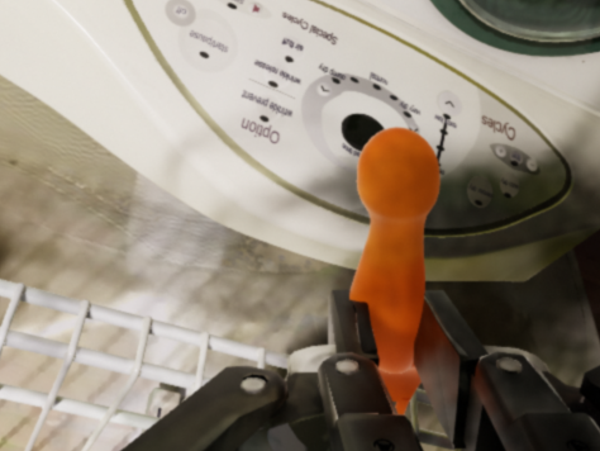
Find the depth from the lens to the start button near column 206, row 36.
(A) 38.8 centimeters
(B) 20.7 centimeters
(A)
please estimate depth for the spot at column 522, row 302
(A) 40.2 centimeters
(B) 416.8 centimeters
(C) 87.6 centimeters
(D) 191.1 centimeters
(C)
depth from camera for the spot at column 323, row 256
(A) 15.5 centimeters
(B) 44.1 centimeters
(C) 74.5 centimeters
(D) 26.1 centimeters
(B)
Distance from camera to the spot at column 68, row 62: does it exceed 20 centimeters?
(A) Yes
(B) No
(A)
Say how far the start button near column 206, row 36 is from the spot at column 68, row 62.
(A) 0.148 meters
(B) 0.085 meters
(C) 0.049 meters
(B)
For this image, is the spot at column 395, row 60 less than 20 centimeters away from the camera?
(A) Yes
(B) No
(B)
